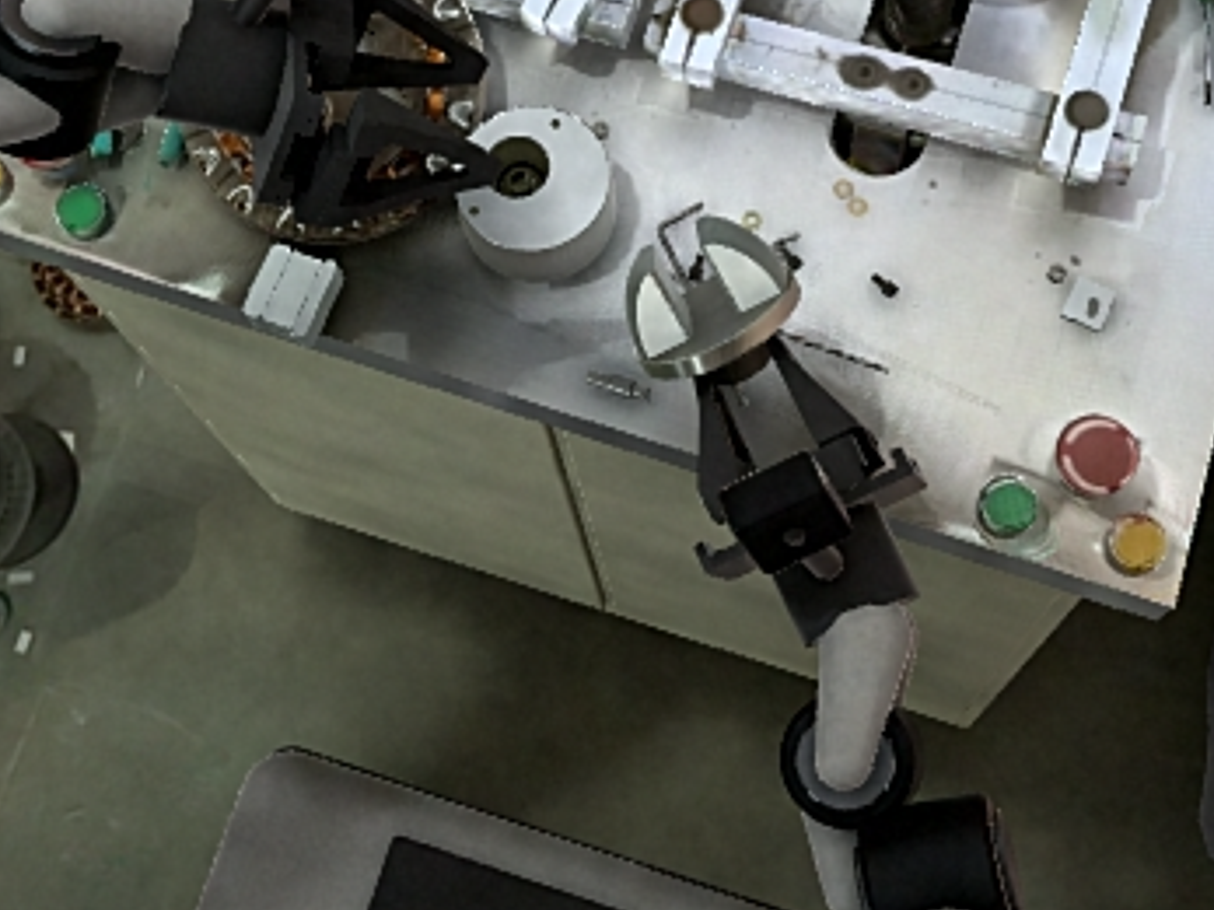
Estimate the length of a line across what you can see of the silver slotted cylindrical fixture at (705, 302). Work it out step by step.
Physical size ~ 7.6 cm
Opposite edges: (666, 381), (743, 227)
Size in the image = sqrt((743 - 666)**2 + (381 - 227)**2) = 172 px
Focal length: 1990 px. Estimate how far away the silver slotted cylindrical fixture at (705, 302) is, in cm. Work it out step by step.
Depth = focal length * physical size / size in the image = 1990 * 7.6 / 172 = 87.9 cm
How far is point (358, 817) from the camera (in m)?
1.56
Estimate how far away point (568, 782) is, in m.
1.76
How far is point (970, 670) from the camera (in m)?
1.41
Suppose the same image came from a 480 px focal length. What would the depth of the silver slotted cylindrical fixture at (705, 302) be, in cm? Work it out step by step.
Depth = focal length * physical size / size in the image = 480 * 7.6 / 172 = 21.2 cm
